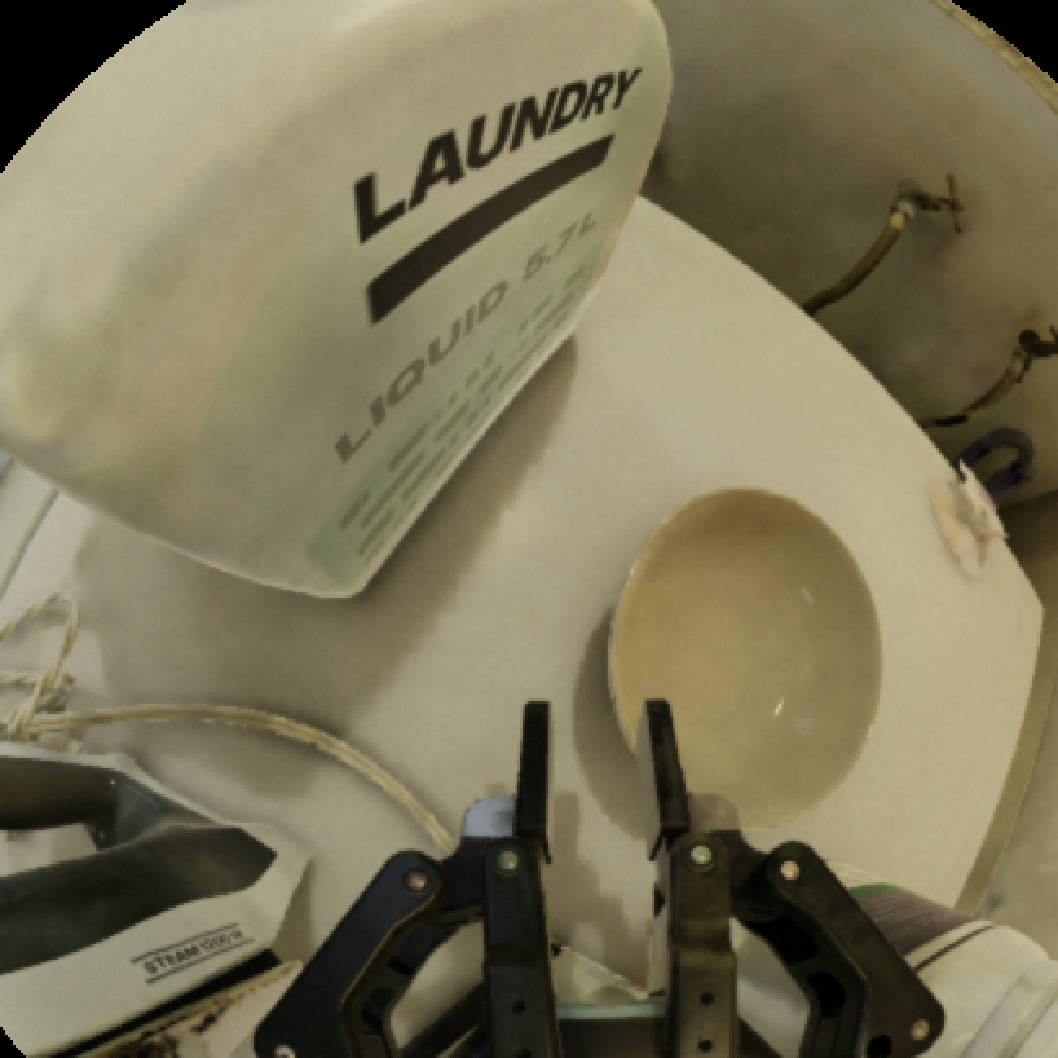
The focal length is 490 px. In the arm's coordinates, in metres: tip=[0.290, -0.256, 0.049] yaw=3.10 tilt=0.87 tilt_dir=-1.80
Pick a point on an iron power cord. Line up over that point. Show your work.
Iron power cord: pixel (407, 805)
Going straight down, the gripper lands at: (542, 704)
Gap right in the picture ≈ -0.058 m
Gap up in the picture ≈ -0.043 m
Picture right, in the arm's axes = (cos(yaw), sin(yaw)) = (cos(3.10), sin(3.10)) = (-0.999, 0.042)
Picture up, in the arm's axes = (-sin(yaw), cos(yaw)) = (-0.042, -0.999)
Move = gap right · picture right + gap up · picture up = -0.058 · (-0.999, 0.042) + (-0.043) · (-0.042, -0.999) = (0.060, 0.041) m
Target = tip + move = (0.290, -0.256) + (0.060, 0.041) = (0.350, -0.215) m
Length of the move = √(0.060² + 0.041²) = 0.073 m
Lined up to begin with (within 0.02 m)? 0.073 ≥ 0.02, so no
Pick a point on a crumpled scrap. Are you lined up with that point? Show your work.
Crumpled scrap: pixel (973, 518)
Going straight down, the gripper lands at: (542, 704)
Gap right in the picture ≈ 0.327 m
Gap up in the picture ≈ 0.120 m
Picture right, in the arm's axes = (cos(yaw), sin(yaw)) = (cos(3.10), sin(3.10)) = (-0.999, 0.042)
Picture up, in the arm's axes = (-sin(yaw), cos(yaw)) = (-0.042, -0.999)
Move = gap right · picture right + gap up · picture up = 0.327 · (-0.999, 0.042) + 0.120 · (-0.042, -0.999) = (-0.332, -0.106) m
Target = tip + move = (0.290, -0.256) + (-0.332, -0.106) = (-0.042, -0.362) m
Length of the move = √((-0.332)² + (-0.106)²) = 0.349 m
Lined up (within 0.02 m)? 0.349 ≥ 0.02, so no
